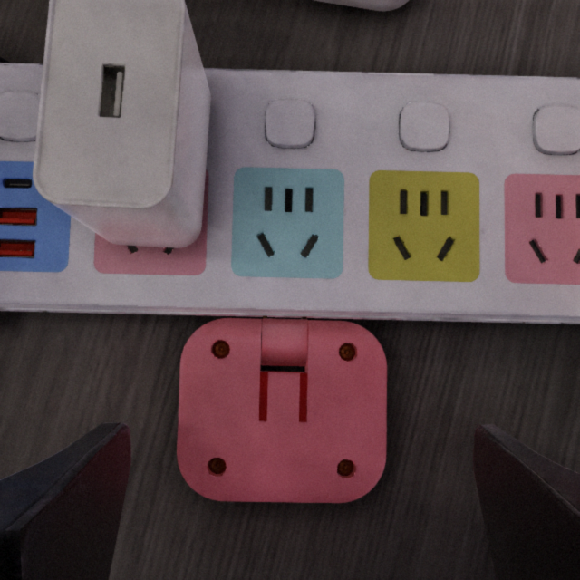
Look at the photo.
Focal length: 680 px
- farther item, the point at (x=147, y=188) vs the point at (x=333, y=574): The point at (x=333, y=574)
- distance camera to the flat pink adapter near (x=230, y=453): 21.0 cm
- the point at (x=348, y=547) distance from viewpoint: 23.1 cm
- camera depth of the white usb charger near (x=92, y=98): 15.6 cm
